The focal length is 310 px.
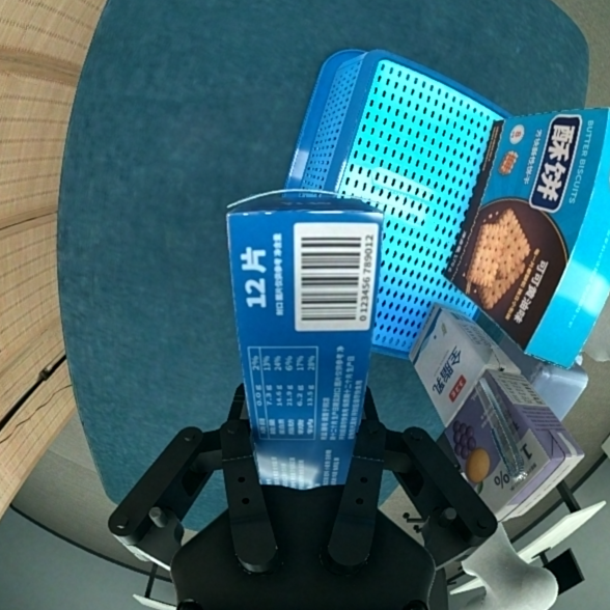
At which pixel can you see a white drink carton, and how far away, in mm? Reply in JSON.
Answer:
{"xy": [449, 369], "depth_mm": 223}

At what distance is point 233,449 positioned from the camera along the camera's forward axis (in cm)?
10.9

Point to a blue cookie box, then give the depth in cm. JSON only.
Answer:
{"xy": [558, 230], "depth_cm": 13.1}

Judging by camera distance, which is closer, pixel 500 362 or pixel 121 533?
pixel 121 533

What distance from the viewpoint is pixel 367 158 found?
229 millimetres

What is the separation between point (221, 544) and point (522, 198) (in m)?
0.250

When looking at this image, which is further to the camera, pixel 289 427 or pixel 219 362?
pixel 219 362

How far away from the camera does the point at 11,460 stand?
0.695 metres

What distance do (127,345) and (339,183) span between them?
0.394m

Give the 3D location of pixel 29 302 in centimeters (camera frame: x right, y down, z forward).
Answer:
(-104.6, -1.5, 82.9)

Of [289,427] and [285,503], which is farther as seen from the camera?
[289,427]

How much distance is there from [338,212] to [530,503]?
207 millimetres

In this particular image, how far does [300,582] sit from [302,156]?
1.159ft

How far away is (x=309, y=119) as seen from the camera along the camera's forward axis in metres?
0.298

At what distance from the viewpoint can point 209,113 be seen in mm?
294

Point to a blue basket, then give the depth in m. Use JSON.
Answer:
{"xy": [358, 112], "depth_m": 0.213}

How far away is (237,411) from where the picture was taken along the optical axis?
13.6 centimetres

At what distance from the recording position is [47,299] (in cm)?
94.1

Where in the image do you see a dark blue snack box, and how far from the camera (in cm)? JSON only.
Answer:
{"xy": [319, 301], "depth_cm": 9.8}

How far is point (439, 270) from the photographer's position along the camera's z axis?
0.883 feet

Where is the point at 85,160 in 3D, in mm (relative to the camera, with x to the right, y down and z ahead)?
(-294, -196, 304)
